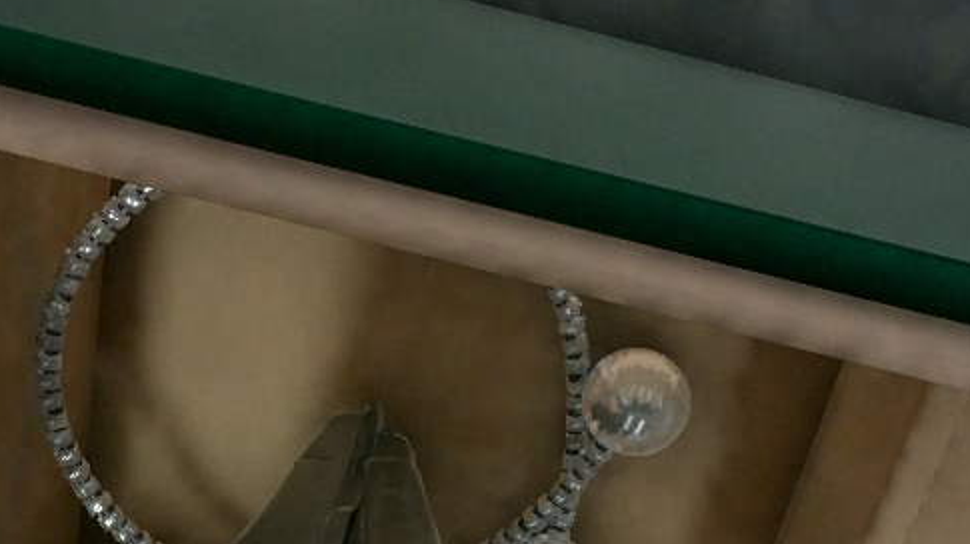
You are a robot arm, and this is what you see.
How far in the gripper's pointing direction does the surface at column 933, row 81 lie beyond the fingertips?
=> Approx. 22 millimetres.
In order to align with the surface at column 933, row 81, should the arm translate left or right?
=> Right.
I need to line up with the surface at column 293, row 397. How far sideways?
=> Left by 8 millimetres.
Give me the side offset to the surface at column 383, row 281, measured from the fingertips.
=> Right by 2 millimetres.
